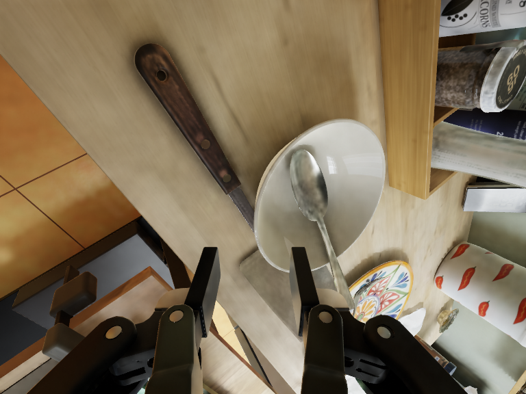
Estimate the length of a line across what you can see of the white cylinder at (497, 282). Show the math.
Actual size ≈ 13.1 cm
Edge pixels: (476, 314), (511, 262)
Size in pixels = √((511 - 476)² + (314 - 262)²) = 63 px
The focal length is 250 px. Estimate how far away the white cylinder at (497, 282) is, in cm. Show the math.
Distance from the camera = focal length × actual size / size in pixels = 250 × 13.1 / 63 = 52.0 cm
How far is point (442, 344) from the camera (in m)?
1.001
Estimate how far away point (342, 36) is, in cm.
21.8
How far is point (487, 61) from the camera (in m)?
0.200
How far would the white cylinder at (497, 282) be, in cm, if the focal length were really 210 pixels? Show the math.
Distance from the camera = focal length × actual size / size in pixels = 210 × 13.1 / 63 = 43.7 cm
